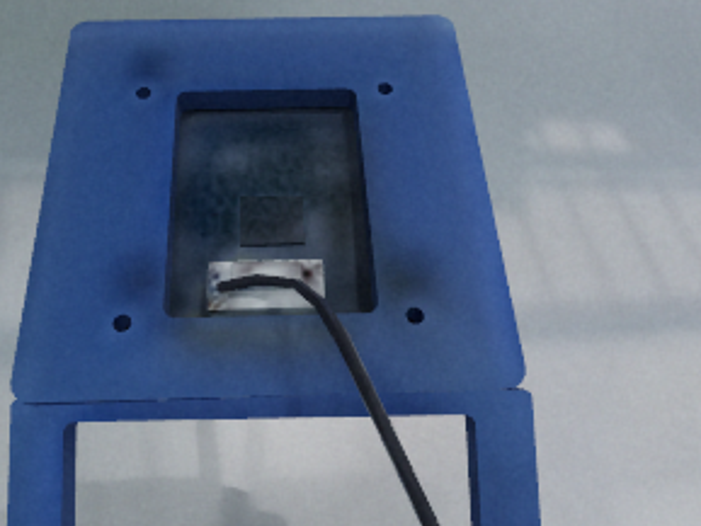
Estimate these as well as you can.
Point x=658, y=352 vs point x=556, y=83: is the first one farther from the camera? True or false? False
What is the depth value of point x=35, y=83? Roughly 24.2 cm
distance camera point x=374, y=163 Roughly 6.7 cm
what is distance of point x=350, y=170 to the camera Roughly 7.1 cm
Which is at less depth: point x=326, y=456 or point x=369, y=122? Point x=369, y=122
